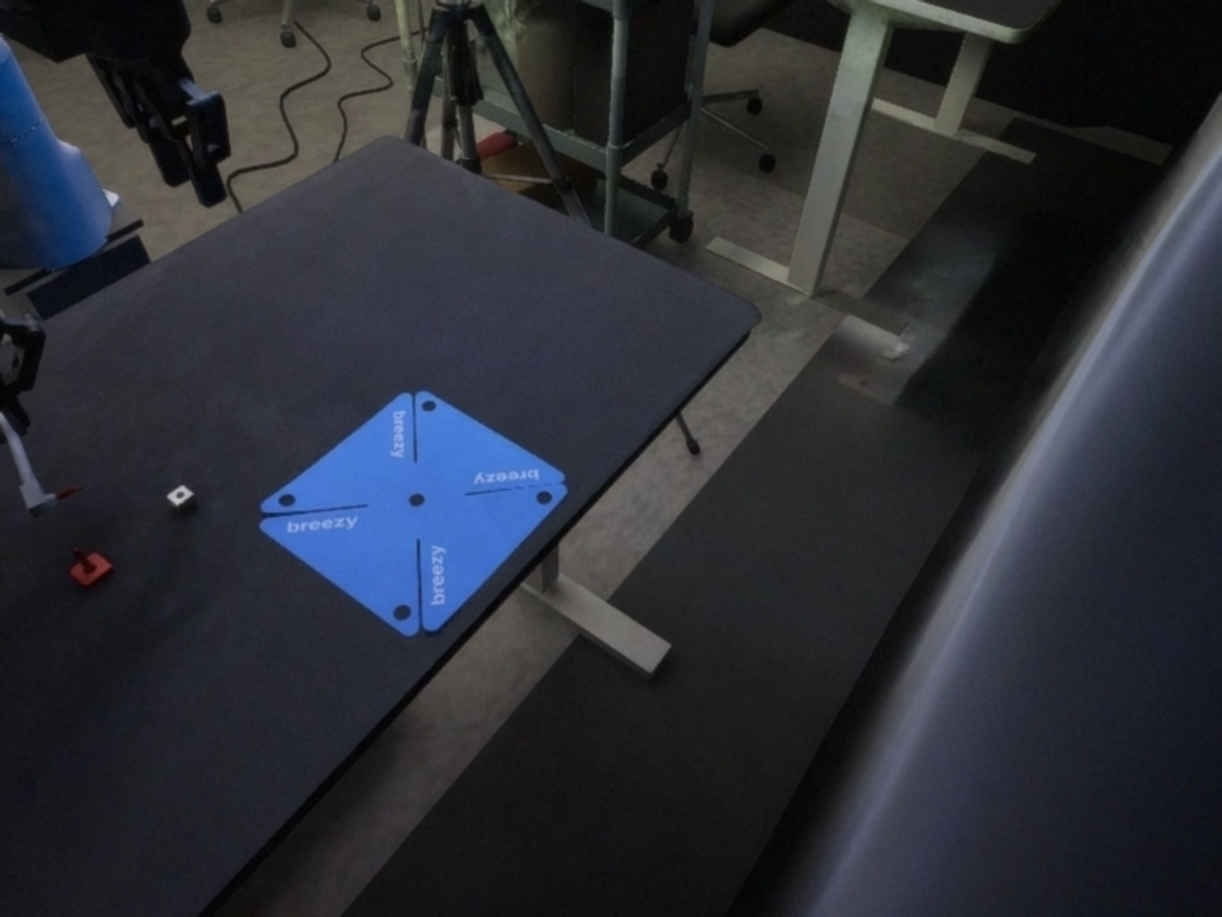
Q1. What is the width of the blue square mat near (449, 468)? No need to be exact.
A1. 0.2 m

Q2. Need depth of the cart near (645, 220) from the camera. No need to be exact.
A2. 2.2 m

